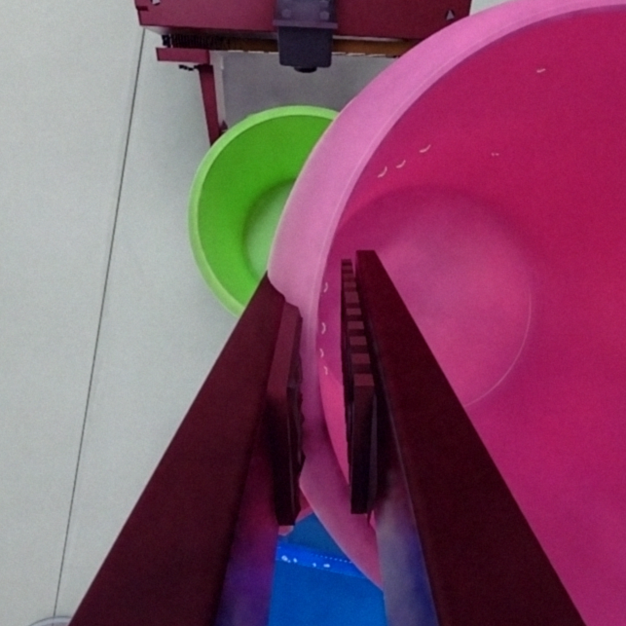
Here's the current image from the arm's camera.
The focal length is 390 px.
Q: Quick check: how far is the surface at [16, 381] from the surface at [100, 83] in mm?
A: 221
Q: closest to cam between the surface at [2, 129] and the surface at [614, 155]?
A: surface at [614, 155]
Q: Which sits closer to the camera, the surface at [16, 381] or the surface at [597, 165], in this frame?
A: surface at [597, 165]
